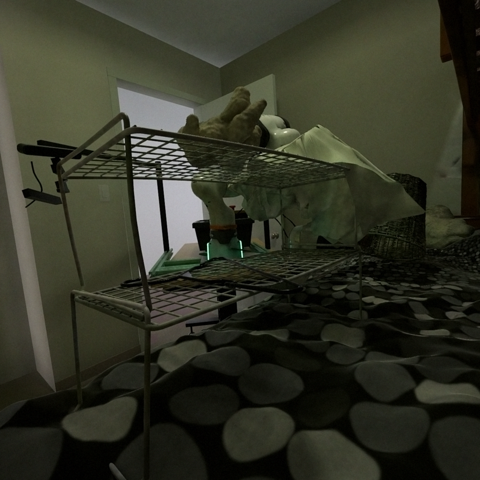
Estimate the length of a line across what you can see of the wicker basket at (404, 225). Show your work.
True size ≈ 26.2 cm
Opposite edges: (361, 250), (425, 235)
Size in pixels = √((425 - 361)² + (250 - 235)²) = 66 px
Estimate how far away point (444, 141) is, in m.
1.68
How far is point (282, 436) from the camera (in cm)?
32.0
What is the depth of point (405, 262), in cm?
110.9
